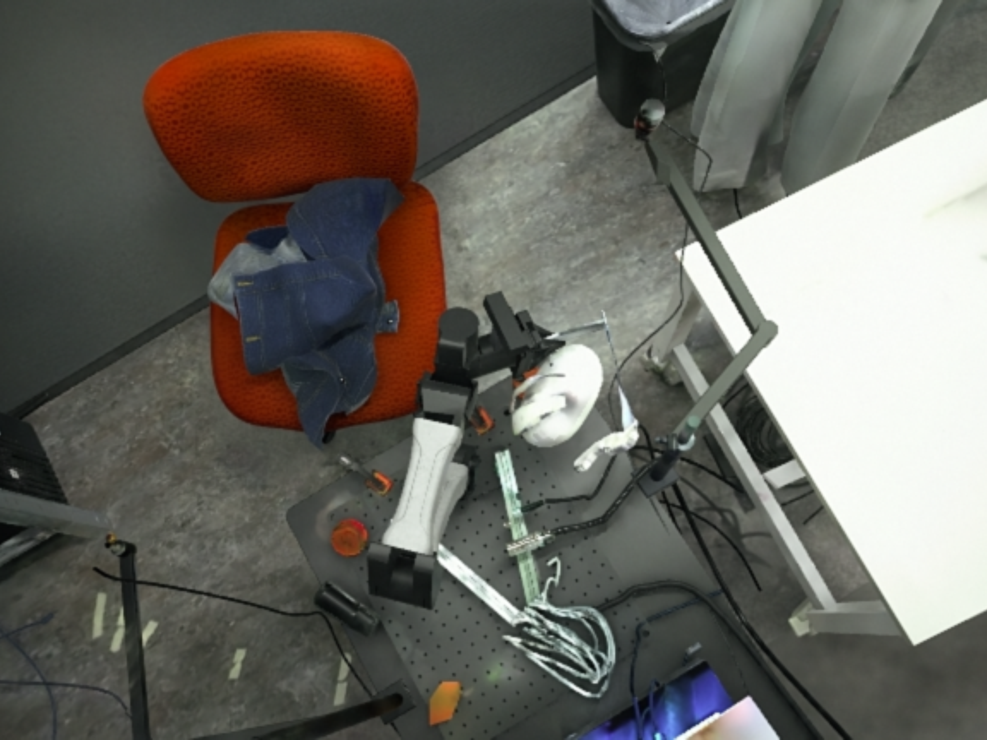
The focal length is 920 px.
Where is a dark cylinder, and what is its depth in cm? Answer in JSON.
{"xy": [364, 622], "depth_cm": 152.6}
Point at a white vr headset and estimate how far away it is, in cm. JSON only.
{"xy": [574, 387], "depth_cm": 136.8}
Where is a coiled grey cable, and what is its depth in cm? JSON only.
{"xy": [562, 612], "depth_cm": 149.9}
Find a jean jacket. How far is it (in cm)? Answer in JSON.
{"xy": [329, 331], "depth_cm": 175.3}
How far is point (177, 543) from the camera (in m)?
2.409
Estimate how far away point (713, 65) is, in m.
2.106
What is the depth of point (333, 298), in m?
1.738
